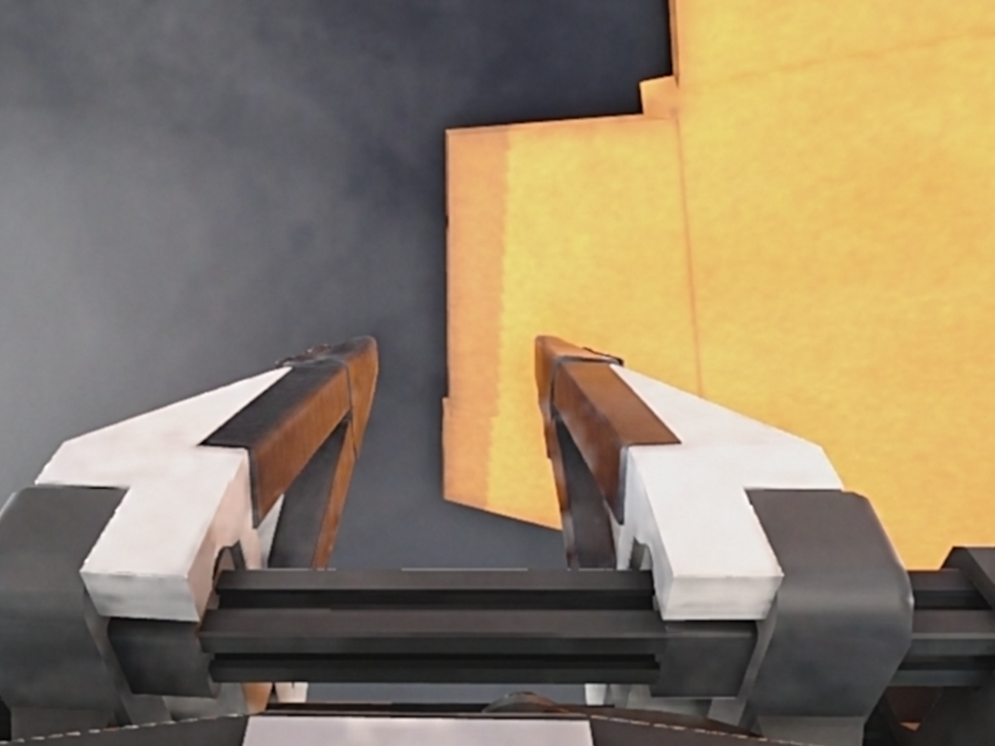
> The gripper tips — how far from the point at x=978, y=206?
~4.5 inches
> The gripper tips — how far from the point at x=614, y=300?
~1.7 inches
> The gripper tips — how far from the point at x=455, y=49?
~2.8 inches
